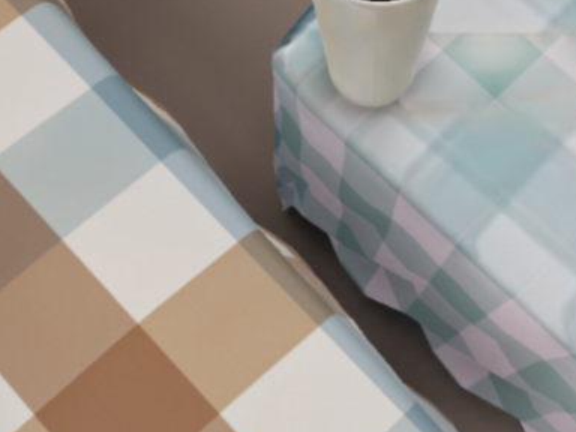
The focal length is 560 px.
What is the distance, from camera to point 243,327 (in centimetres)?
29.4

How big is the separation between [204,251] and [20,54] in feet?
0.53

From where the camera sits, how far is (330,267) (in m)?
0.74

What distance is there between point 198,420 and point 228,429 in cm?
1.6

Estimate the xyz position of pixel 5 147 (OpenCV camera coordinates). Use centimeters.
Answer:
(-14.8, -3.5, 34.2)

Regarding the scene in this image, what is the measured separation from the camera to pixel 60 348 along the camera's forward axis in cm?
30.4

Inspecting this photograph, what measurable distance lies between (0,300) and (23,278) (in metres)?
0.01

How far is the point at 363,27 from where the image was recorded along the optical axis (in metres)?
0.31

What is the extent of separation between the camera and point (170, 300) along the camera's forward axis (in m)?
0.30

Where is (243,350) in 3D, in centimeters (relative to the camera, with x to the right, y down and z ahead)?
(-1.9, 7.0, 29.1)

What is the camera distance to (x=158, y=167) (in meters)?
0.33

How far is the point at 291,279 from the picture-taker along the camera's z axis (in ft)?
0.98

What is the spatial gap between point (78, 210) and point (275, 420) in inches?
6.05

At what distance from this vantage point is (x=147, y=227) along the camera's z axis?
31.8cm

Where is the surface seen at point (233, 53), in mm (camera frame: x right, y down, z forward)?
(-67, -231, 860)

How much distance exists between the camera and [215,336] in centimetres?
29.5
